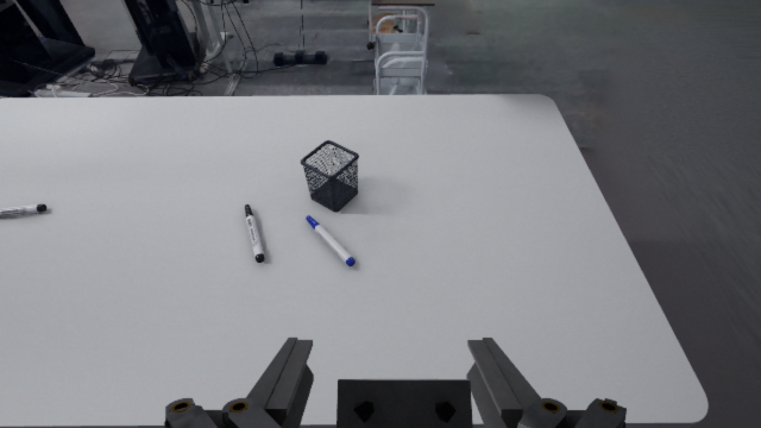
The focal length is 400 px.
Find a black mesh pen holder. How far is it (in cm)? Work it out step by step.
Position in the image: (325, 200)
Endpoints: (328, 209), (330, 140)
Size in the image = sqrt((330 - 328)**2 + (209 - 140)**2) = 69 px
Physical size ~ 12.7 cm
Distance = focal length * physical size / size in the image = 400 * 12.7 / 69 = 73.6 cm
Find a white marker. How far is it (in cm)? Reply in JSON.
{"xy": [35, 209], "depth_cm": 74.6}
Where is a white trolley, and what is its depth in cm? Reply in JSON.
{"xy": [400, 54], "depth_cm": 192.4}
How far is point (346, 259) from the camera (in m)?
0.663
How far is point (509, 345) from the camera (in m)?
0.579
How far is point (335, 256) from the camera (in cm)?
68.5
